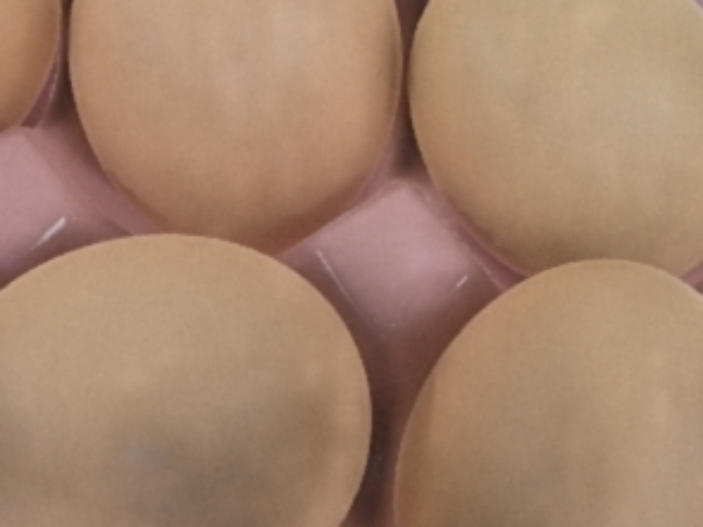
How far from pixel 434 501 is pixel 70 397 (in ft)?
0.127

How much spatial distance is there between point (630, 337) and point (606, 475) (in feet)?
0.046

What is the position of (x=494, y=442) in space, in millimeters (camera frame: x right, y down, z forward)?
(14, 18, 114)

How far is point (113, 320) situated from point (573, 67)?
0.057 metres

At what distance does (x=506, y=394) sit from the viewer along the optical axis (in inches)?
4.51

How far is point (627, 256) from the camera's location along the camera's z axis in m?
0.137

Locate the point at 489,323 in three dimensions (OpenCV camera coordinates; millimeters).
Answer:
(15, 6, 123)

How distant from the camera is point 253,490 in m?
0.111

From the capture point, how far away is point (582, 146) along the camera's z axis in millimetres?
128

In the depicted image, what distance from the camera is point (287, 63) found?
13.0 centimetres

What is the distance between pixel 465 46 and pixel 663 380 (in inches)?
1.74

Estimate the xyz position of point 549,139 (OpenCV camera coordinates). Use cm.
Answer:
(2.2, -1.4, 12.8)

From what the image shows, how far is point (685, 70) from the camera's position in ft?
0.425

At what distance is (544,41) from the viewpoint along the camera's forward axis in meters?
0.126

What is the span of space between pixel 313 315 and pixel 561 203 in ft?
0.108

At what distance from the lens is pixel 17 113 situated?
5.84 inches

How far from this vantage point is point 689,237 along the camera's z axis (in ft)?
0.450
